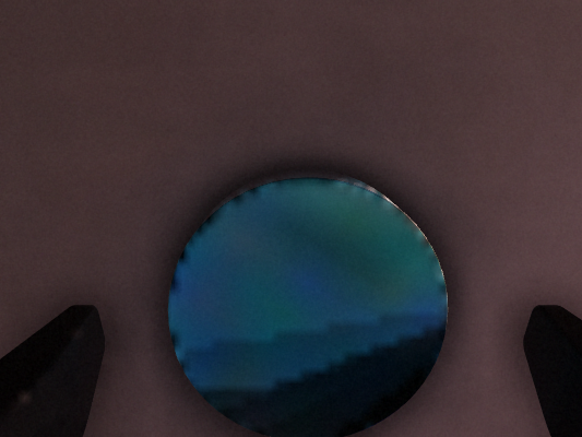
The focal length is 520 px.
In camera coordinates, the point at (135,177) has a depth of 10.4 cm.
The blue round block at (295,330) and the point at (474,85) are 5.8 cm apart.
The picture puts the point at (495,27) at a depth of 9.8 cm.
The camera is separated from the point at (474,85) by 10.0 cm.
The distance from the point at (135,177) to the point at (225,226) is 2.5 cm.
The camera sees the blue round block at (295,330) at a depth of 9.5 cm.
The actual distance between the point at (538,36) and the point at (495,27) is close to 0.9 cm.
